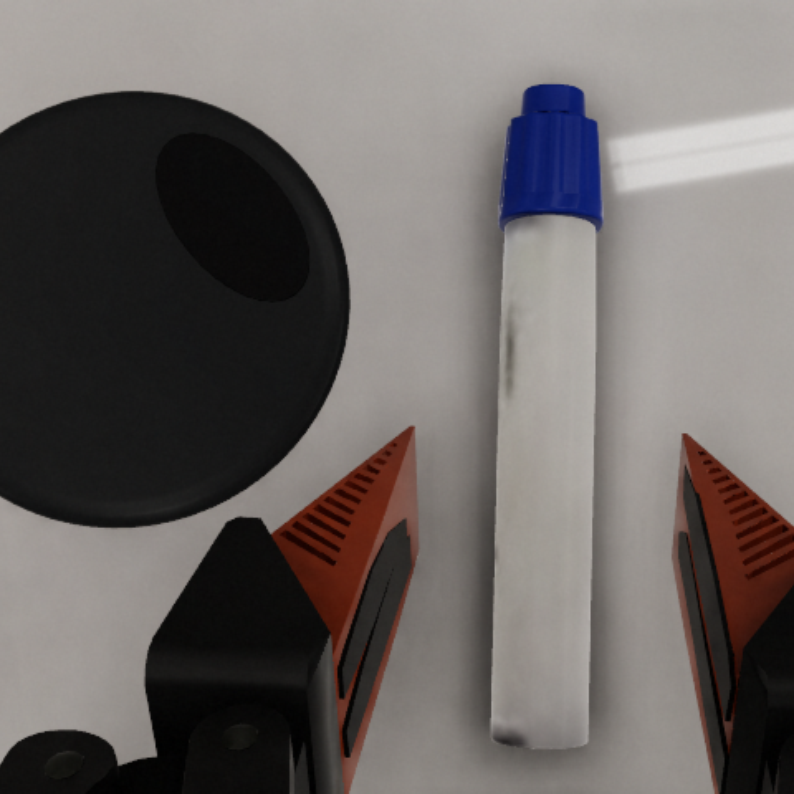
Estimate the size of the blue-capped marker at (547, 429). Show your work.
Actual span ~ 12.4 cm
Opposite edges: (543, 749), (552, 84)
Span in the image = sqrt((552 - 543)**2 + (749 - 84)**2) = 665 px
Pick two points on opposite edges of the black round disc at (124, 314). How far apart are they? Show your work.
Actual span ~ 9.0 cm
Opposite edges: (124, 91), (124, 527)
Span in the image = 527 - 91 = 436 px
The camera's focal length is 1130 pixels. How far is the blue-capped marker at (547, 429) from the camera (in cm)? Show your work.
Depth = focal length * actual span / span in the image = 1130 * 12.4 / 665 = 21.1 cm
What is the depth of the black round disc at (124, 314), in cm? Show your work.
Depth = focal length * actual span / span in the image = 1130 * 9.0 / 436 = 23.3 cm
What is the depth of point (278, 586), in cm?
14.7
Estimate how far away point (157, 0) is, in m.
0.241
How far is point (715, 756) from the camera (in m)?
0.152
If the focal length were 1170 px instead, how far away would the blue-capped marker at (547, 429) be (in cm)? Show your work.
Depth = focal length * actual span / span in the image = 1170 * 12.4 / 665 = 21.8 cm
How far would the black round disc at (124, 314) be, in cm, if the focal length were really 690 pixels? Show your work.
Depth = focal length * actual span / span in the image = 690 * 9.0 / 436 = 14.2 cm
